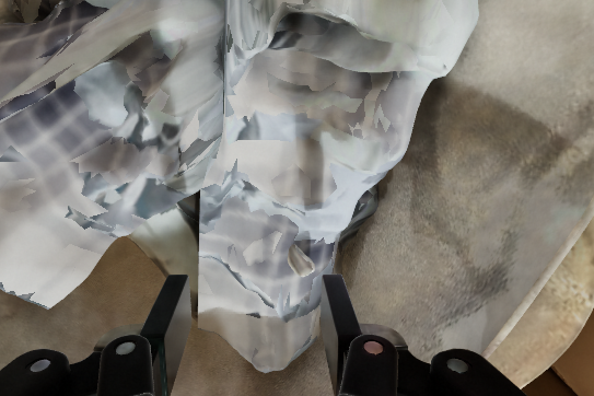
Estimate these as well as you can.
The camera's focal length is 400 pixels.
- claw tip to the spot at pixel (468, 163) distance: 9.3 cm
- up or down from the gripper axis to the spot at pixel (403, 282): down
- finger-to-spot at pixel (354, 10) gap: 10.5 cm
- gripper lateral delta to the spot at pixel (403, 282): right 6.5 cm
